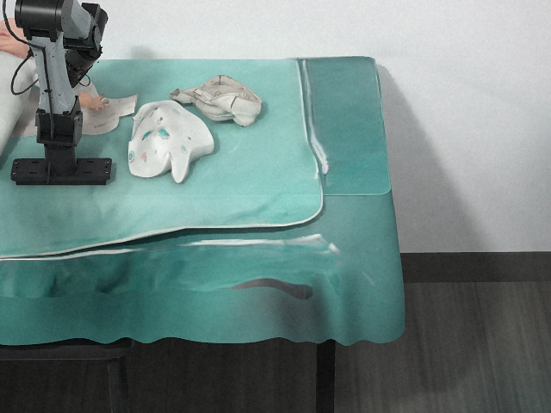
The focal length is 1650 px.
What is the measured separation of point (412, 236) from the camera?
4.113 m

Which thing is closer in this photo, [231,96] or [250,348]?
[231,96]

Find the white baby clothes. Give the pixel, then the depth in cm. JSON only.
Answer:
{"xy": [170, 132], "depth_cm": 334.8}

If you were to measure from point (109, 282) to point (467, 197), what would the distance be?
1135 mm

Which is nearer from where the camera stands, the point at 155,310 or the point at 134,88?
the point at 155,310

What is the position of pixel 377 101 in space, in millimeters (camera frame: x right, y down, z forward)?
(222, -228, 3601)

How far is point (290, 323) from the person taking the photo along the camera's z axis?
322.5 cm

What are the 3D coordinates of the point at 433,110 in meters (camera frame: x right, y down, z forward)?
(0.373, -0.227, 3.912)

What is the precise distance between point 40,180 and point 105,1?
611 millimetres

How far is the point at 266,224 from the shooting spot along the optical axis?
328.6 cm

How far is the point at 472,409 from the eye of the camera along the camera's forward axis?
377.3cm

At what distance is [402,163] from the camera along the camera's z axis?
3.994m

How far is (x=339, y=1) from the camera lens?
147.60 inches

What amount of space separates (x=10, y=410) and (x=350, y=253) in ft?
3.117

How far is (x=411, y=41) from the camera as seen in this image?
3.809 m

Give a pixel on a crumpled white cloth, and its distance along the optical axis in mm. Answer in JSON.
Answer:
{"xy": [217, 100], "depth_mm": 3497}

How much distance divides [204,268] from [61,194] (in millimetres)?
322

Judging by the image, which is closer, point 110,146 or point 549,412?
point 110,146

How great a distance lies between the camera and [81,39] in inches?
130.00
